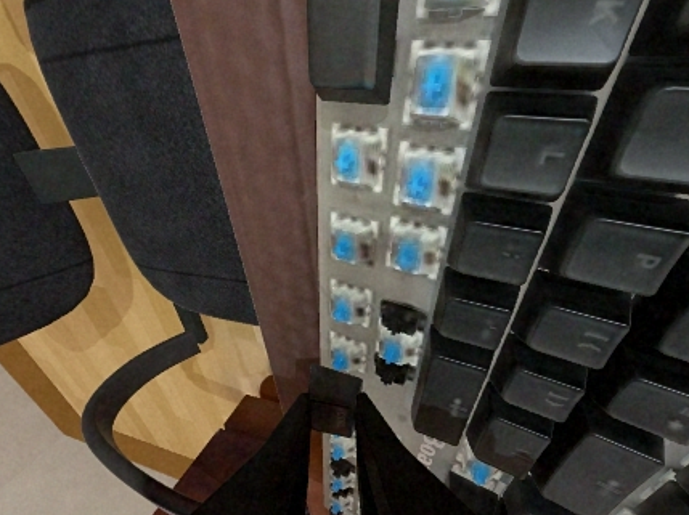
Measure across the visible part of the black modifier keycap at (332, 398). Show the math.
Physical size ≈ 2.2 cm
Opposite edges: (325, 433), (338, 370)
Apparent size = sqrt((338 - 325)^2 + (433 - 370)^2) = 64 px
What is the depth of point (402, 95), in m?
0.073
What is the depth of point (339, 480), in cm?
17.4
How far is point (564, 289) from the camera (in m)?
0.068
